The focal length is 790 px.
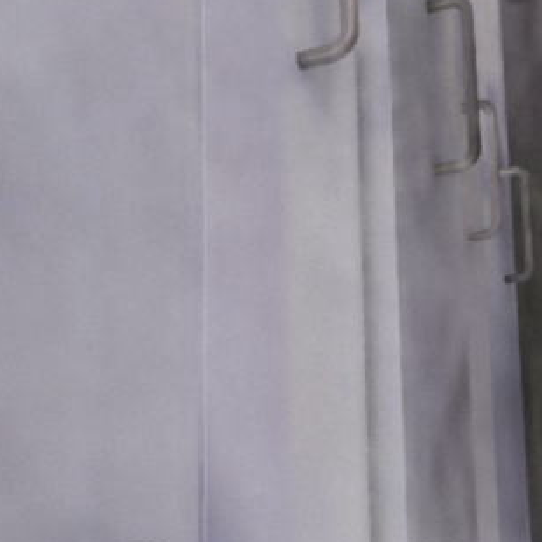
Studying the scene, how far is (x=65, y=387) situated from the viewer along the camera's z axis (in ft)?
0.639

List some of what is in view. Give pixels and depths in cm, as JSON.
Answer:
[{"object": "drawer", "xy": [254, 217], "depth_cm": 29.0}]

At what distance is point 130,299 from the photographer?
0.223 m

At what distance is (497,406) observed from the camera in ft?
2.048

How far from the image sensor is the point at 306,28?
0.357 m

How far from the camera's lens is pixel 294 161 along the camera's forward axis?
328mm

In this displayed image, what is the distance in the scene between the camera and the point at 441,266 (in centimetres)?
45.1

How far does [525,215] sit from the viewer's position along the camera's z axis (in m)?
0.711

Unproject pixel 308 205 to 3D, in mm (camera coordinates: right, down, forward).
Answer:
(16, -26, 335)

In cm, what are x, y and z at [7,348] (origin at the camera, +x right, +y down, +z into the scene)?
(-5.9, 1.8, 18.1)

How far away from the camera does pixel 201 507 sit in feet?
0.775
